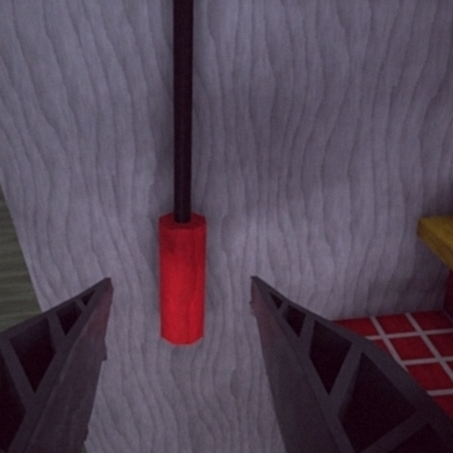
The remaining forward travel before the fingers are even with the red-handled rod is 1.1 cm.
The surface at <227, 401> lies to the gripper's right.
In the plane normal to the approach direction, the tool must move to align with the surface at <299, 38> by 3.0 cm right and 6.6 cm up.
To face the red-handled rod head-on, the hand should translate 0.1 cm left and 1.0 cm up.
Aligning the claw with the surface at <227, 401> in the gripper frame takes 1.8 cm right and 6.5 cm down.
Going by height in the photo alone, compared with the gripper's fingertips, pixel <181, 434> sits lower.
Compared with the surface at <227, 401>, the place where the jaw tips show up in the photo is higher.
